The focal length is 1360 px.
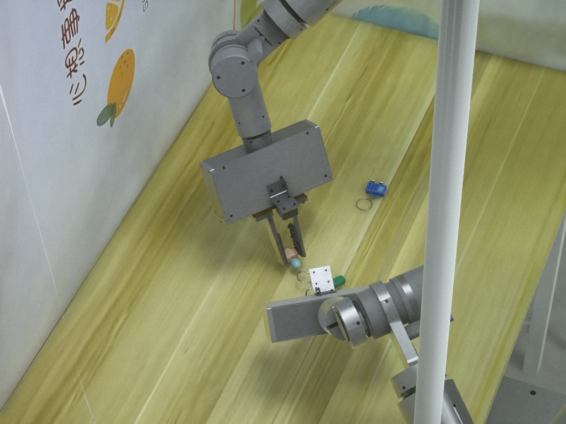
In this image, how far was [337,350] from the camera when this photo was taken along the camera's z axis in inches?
71.33

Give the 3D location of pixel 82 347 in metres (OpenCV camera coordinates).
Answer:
(-0.271, 0.183, 1.830)

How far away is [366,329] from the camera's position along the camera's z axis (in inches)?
60.20

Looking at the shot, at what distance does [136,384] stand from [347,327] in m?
0.395

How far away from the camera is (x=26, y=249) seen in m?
1.615

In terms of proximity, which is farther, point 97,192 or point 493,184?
point 493,184

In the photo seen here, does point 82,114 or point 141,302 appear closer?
point 82,114

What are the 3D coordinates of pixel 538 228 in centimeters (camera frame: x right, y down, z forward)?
(36.5, 2.4, 193.8)

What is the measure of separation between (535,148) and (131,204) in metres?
0.611

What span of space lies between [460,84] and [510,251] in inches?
44.16

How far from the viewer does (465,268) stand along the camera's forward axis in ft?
6.220

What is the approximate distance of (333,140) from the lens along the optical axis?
2069 mm

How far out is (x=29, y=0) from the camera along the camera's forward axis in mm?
1439

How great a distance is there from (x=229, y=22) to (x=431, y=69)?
0.331m

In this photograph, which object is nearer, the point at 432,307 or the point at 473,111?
the point at 432,307

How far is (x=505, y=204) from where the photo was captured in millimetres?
1971

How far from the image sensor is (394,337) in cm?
152.1
